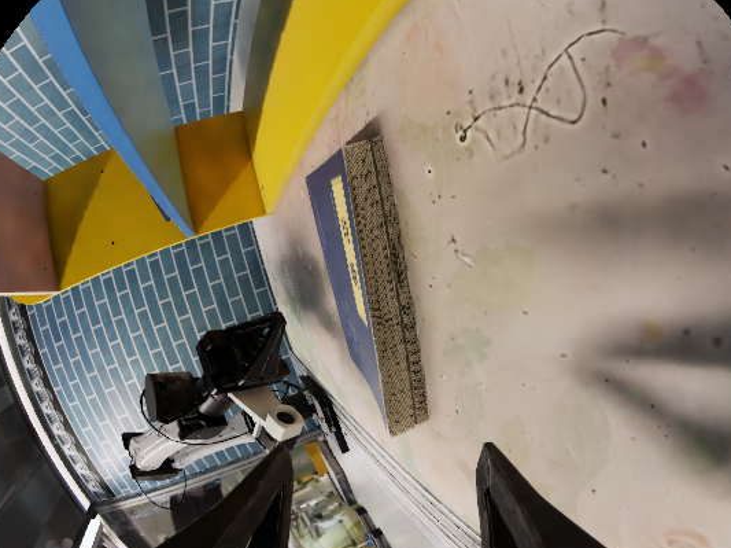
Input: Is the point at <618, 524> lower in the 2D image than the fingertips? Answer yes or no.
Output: Yes.
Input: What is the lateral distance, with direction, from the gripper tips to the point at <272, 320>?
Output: About 11.3 cm left.
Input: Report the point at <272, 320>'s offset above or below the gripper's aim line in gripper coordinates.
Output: The up/down offset of the point at <272, 320> from the tool axis, in the end effector's frame, is 6.1 cm down.
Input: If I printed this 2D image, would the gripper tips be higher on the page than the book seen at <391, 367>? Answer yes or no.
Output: No.
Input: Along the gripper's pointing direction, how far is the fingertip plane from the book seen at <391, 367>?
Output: 9.2 cm along the approach axis.
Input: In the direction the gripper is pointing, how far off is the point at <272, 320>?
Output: Roughly 20.3 cm.
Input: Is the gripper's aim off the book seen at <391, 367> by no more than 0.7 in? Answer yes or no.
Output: no
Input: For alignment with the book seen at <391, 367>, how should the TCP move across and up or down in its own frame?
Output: Move the gripper 0.5 cm right and 3.0 cm down.
